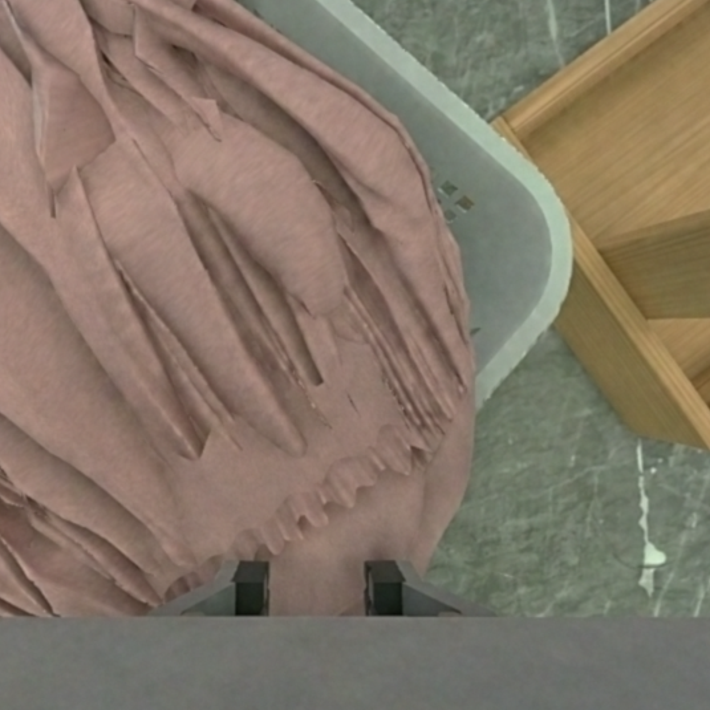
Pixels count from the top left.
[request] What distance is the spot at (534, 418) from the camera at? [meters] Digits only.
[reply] 0.287
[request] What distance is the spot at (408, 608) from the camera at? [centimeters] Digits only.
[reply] 10.3
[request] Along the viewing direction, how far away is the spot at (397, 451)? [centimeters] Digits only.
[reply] 13.9
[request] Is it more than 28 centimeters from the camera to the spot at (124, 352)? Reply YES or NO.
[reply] NO
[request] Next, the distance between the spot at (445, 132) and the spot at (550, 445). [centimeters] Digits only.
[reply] 22.3
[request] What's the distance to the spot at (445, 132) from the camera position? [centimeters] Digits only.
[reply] 17.5
